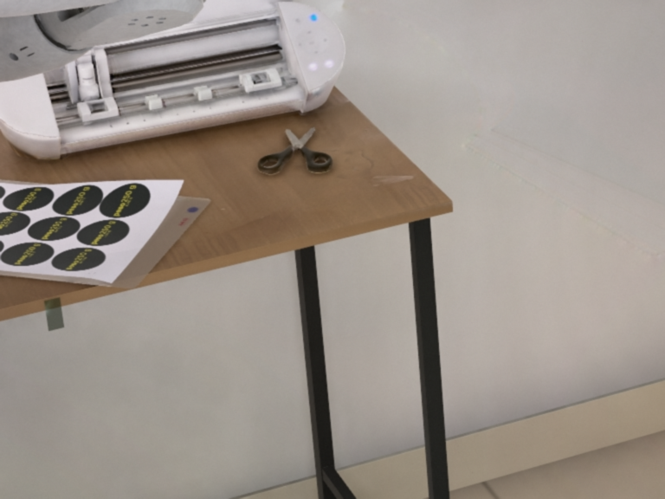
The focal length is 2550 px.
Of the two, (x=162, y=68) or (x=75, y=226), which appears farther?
(x=162, y=68)

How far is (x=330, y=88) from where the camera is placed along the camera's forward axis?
3.16 meters

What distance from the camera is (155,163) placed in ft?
10.13

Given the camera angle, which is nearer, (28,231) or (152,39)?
(28,231)

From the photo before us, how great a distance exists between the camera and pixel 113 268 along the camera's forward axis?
2841mm

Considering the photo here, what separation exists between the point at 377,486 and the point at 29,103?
36.85 inches

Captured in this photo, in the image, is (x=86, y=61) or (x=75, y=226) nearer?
(x=75, y=226)

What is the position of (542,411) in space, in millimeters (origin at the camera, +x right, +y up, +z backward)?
(313, -242, -3793)

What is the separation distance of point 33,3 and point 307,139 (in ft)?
2.87

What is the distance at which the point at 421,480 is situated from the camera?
3.75 metres

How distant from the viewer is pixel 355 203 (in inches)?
116.07

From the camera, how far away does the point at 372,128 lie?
10.263 feet

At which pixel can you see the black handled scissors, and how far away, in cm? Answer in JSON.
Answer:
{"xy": [315, 168], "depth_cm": 302.3}

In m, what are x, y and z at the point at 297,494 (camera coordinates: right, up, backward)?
(-0.051, -0.353, -3.680)

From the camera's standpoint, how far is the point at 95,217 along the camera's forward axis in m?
2.96

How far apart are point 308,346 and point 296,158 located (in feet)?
1.67

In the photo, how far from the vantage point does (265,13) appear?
125.98 inches

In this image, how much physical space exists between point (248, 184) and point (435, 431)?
1.239ft
